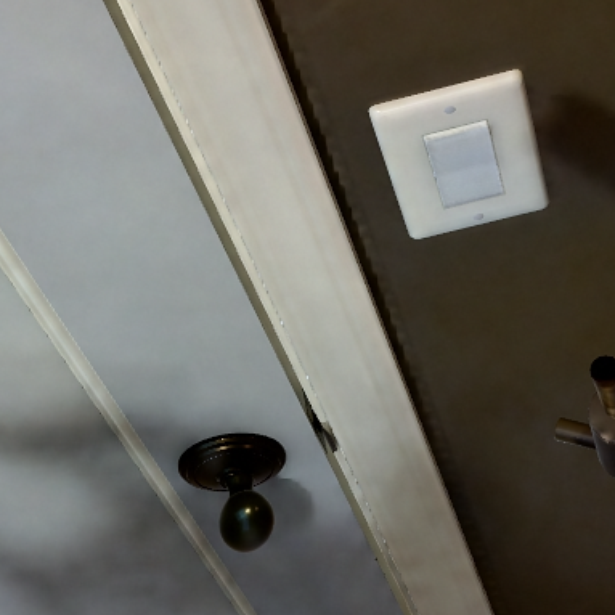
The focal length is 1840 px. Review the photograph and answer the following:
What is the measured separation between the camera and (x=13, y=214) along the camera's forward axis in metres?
0.93

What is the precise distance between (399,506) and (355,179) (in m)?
0.36

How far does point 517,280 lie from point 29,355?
28.6 cm

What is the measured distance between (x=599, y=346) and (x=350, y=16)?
0.36 meters

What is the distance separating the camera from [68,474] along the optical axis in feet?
3.93

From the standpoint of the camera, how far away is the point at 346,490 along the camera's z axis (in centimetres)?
126.1

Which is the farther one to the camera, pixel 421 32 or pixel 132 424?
pixel 132 424

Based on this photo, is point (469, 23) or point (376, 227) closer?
point (469, 23)

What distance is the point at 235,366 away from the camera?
108.9cm

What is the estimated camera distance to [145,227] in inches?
37.76

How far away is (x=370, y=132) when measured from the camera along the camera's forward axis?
91.8 centimetres

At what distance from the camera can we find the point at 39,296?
3.301 feet

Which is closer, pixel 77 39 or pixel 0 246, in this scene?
pixel 77 39

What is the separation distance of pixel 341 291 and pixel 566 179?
0.14m

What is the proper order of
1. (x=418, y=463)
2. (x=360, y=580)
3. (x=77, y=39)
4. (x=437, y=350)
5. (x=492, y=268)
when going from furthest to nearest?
(x=360, y=580) → (x=418, y=463) → (x=437, y=350) → (x=492, y=268) → (x=77, y=39)

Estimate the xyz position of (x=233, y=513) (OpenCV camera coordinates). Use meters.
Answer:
(-0.046, 0.127, 1.139)

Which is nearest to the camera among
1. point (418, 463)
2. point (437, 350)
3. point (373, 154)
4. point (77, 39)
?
point (77, 39)

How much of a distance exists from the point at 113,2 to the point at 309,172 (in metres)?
0.14

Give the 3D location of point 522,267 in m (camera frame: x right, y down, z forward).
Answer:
(0.121, -0.023, 1.040)

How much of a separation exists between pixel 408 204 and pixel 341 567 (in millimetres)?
451

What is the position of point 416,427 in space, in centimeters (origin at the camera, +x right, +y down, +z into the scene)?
(6.8, 7.5, 115.2)

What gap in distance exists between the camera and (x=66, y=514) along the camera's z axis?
4.084 ft

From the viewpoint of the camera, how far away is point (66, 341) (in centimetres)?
104.8
